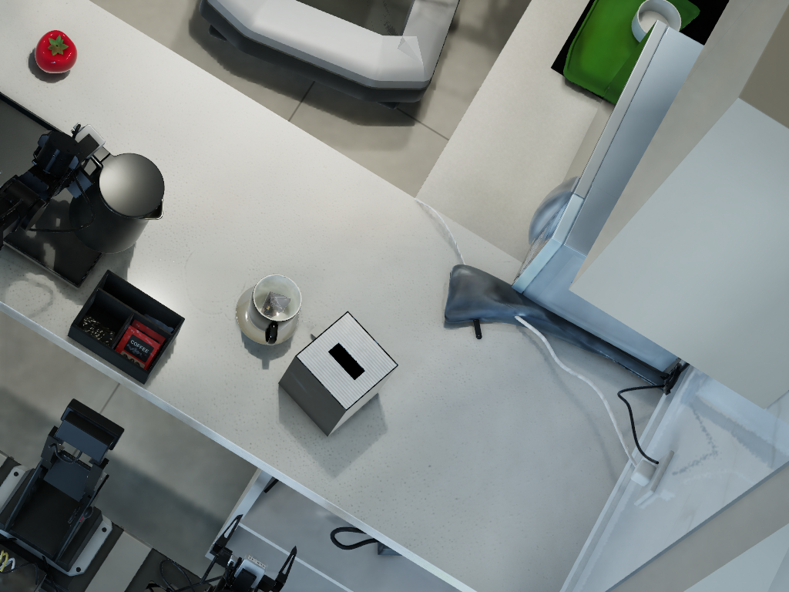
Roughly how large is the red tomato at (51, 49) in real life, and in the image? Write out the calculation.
Actual span ≈ 7.6 cm
Edge pixels: (40, 38), (70, 68)
Span in the image = √((70 − 40)² + (68 − 38)²) = 42 px
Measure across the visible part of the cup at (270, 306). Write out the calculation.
Actual span ≈ 10.8 cm
Edge pixels: (255, 326), (291, 279)
Span in the image = √((291 − 255)² + (326 − 279)²) = 59 px
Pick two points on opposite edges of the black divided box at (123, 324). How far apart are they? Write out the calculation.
Actual span ≈ 16.5 cm
Edge pixels: (86, 301), (165, 352)
Span in the image = √((165 − 86)² + (352 − 301)²) = 94 px
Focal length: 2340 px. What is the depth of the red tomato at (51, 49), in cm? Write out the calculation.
Depth = focal length × actual span / span in the image = 2340 × 7.6 / 42 = 423.4 cm
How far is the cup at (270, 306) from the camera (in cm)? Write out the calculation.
Depth = focal length × actual span / span in the image = 2340 × 10.8 / 59 = 428.3 cm
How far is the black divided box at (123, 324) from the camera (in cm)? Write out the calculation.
Depth = focal length × actual span / span in the image = 2340 × 16.5 / 94 = 410.7 cm
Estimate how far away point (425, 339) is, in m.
4.280
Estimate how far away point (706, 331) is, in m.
3.361
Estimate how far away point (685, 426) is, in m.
4.019
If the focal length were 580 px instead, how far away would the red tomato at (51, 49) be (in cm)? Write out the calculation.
Depth = focal length × actual span / span in the image = 580 × 7.6 / 42 = 105.0 cm
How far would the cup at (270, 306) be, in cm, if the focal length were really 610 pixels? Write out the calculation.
Depth = focal length × actual span / span in the image = 610 × 10.8 / 59 = 111.7 cm
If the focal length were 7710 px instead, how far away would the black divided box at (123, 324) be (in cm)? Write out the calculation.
Depth = focal length × actual span / span in the image = 7710 × 16.5 / 94 = 1353.4 cm
